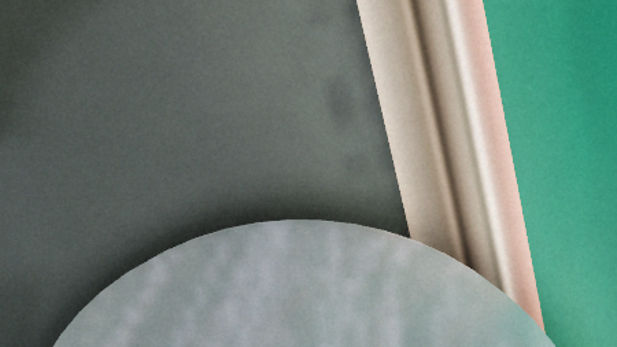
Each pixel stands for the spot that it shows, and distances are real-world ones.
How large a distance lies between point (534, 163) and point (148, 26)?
0.035m

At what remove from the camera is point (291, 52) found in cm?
13.3

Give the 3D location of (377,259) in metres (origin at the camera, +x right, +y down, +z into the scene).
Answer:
(0.006, 0.007, 0.128)

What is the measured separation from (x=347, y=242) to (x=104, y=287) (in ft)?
0.083

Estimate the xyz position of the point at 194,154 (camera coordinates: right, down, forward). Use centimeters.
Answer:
(-1.0, -0.2, 13.7)

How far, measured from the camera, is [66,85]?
13.3 cm

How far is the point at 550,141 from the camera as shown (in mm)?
137

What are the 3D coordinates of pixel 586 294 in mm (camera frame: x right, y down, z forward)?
(25, 11, 144)

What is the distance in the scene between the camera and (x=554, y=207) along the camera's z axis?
0.140 meters

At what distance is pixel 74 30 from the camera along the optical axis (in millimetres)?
131

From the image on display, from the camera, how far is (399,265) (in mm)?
128

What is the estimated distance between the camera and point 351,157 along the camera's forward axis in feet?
0.452

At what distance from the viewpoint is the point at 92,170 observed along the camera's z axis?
13.7cm

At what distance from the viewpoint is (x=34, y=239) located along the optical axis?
0.457ft
